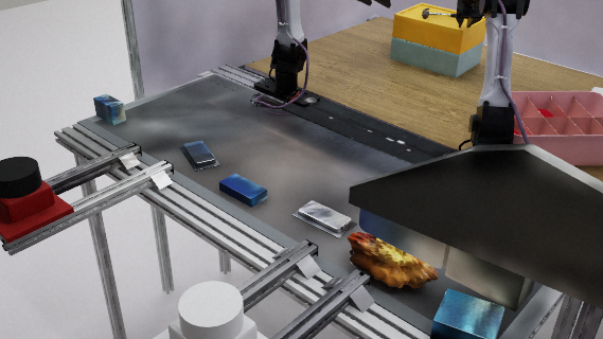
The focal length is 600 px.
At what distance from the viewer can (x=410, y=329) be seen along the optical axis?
943 millimetres

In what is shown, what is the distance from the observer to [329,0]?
212.5 centimetres

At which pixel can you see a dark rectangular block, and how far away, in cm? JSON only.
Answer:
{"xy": [198, 160], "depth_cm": 133.8}

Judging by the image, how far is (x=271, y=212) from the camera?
3.939 feet

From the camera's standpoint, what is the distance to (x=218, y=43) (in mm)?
1821

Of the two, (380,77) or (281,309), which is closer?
(380,77)

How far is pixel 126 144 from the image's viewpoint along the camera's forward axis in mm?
1425

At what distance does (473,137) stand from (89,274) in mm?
1487

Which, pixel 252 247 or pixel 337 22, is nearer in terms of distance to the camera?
pixel 252 247

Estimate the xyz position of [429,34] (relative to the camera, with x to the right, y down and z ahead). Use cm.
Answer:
(38.0, -40.0, 178.2)

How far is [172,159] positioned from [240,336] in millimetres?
640

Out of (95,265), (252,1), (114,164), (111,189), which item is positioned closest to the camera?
(111,189)

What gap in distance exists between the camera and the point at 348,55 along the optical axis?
1.941 metres

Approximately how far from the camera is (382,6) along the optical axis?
2.315m

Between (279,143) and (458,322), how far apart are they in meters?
0.680

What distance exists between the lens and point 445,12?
6.136 feet

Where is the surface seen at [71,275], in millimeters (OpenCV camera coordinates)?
(-822, 381, 2143)

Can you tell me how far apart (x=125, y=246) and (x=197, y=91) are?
0.876m
